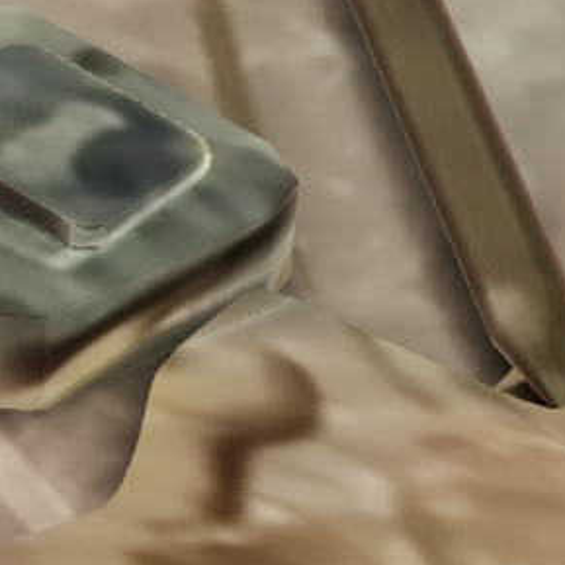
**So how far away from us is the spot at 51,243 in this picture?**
Measured from the camera, the spot at 51,243 is 18.5 inches away.

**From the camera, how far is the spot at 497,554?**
The photo places the spot at 497,554 at a depth of 16.8 inches.

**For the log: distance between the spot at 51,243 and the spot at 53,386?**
A string stretched from the spot at 51,243 to the spot at 53,386 would measure 0.8 inches.

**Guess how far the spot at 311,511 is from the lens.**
The spot at 311,511 lies at roughly 17.1 inches from the camera.

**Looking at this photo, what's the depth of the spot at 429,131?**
Looking through the camera, the spot at 429,131 is about 19.7 inches away.

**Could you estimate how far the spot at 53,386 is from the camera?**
The distance from the camera to the spot at 53,386 comes out to 18.6 inches.

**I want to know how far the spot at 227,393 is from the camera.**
The photo places the spot at 227,393 at a depth of 18.3 inches.

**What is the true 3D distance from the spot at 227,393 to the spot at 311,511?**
distance from the spot at 227,393 to the spot at 311,511 is roughly 1.4 inches

